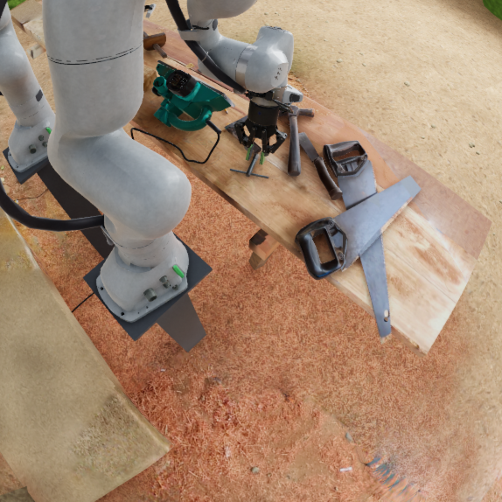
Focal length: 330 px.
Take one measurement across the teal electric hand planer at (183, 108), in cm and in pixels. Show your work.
Actual size ≈ 15.7 cm
Edges: (175, 127), (198, 78)
Apparent size = √((198 - 175)² + (127 - 78)²) = 54 px
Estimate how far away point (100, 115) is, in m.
0.331
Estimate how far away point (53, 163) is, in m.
0.445
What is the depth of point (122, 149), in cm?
41.0
